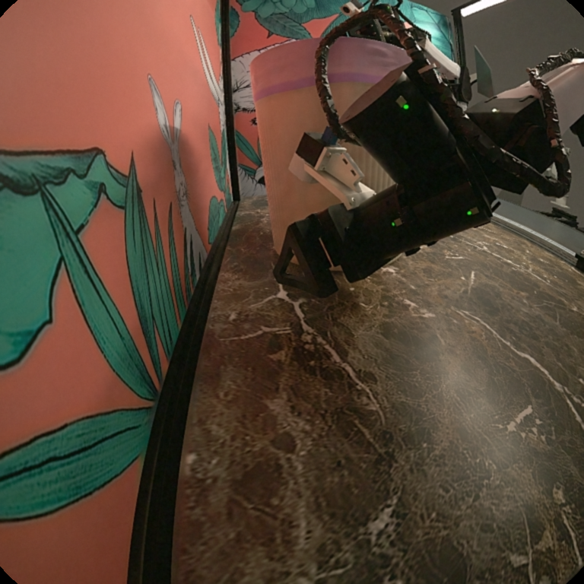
[request] is the container seen at (287,70) behind the surface at (229,392) depth-wise
Yes or no?
[reply] Yes.
[request] Which is the far one, the surface at (448,201) or the surface at (372,78)?
[reply] The surface at (372,78) lies farther out.
[request] Say the depth of the surface at (252,525). Use cm.
[reply] Around 10.9 cm.
[request] Depth to the surface at (313,172), please. Use cm.
[reply] Close to 24.0 cm.
[request] What's the depth to the surface at (429,296), in cm?
[reply] Estimated at 30.6 cm.
